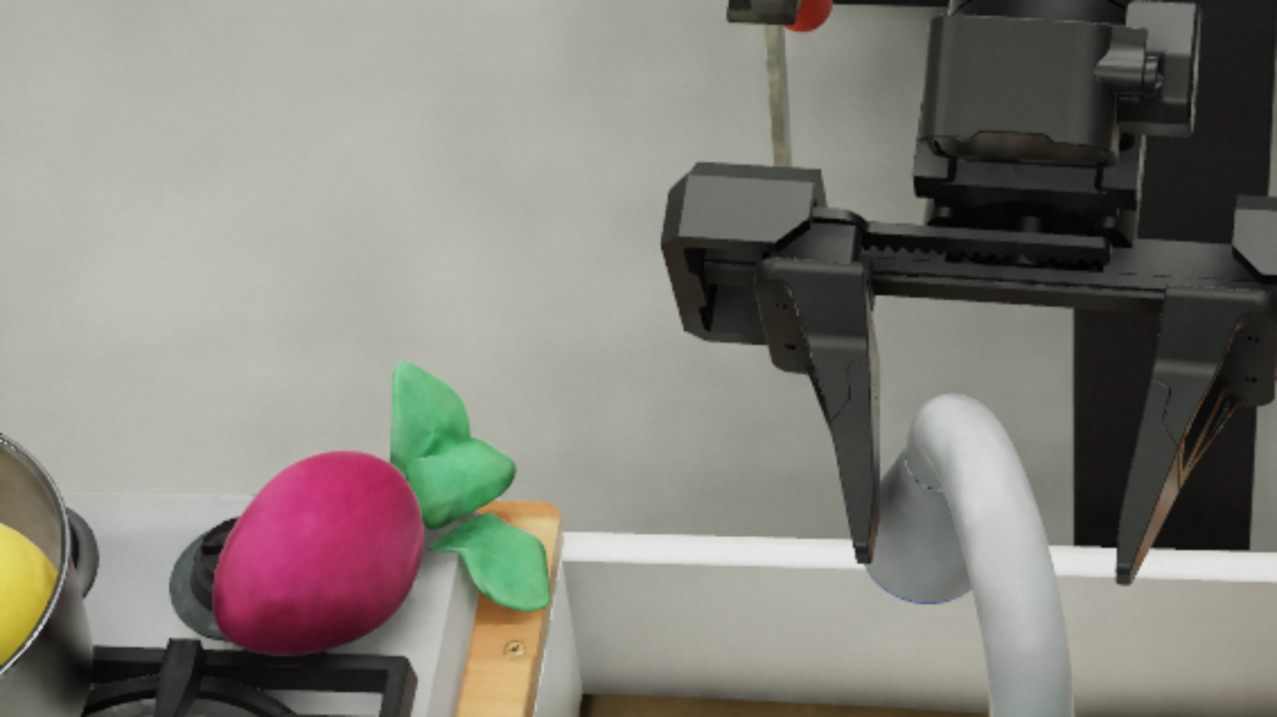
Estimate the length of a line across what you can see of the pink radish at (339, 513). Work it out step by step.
True span ≈ 5.3 cm
Endpoints: (291, 464), (412, 586)
Span in the image = sqrt((412 - 291)^2 + (586 - 464)^2) = 172 px
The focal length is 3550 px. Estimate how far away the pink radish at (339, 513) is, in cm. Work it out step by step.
Distance from the camera = focal length * true span / span in the image = 3550 * 5.3 / 172 = 109.4 cm
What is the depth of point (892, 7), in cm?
216.2
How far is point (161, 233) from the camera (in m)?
2.076
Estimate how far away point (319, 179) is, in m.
2.097
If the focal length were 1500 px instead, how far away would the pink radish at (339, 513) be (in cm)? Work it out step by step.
Distance from the camera = focal length * true span / span in the image = 1500 * 5.3 / 172 = 46.2 cm
